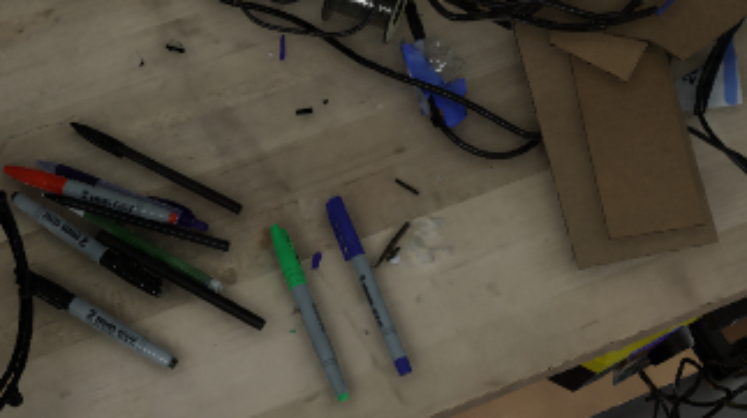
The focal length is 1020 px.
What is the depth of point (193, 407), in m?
0.694
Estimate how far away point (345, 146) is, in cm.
78.1
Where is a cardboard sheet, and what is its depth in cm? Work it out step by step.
Pixel: (616, 114)
Endpoints: (621, 81), (656, 232)
Span in the image = sqrt((656 - 621)^2 + (232 - 81)^2) = 155 px
Physical span: about 11.9 cm
Distance = focal length * physical span / span in the image = 1020 * 11.9 / 155 = 78.3 cm
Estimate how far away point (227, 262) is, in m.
0.739
